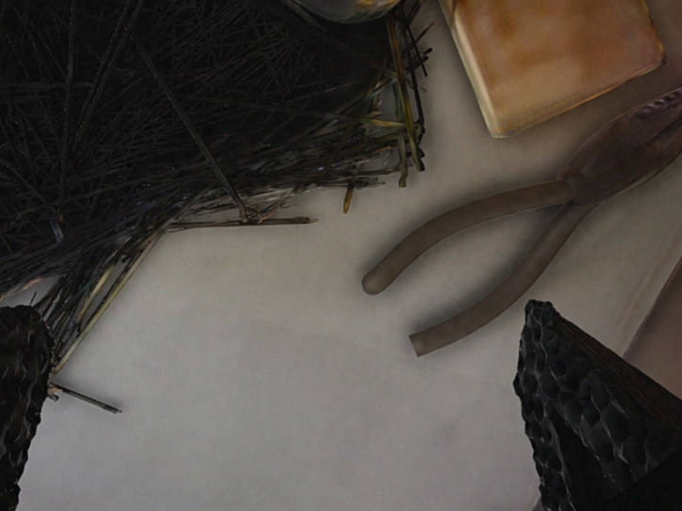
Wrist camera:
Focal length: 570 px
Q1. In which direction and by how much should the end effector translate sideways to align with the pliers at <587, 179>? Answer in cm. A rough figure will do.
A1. Right by 12 cm

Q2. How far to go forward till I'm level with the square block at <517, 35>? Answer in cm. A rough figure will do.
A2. 14 cm

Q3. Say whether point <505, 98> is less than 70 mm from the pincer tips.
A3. No

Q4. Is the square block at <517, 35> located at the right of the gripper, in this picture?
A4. Yes

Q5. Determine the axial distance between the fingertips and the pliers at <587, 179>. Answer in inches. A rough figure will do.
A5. 4 in

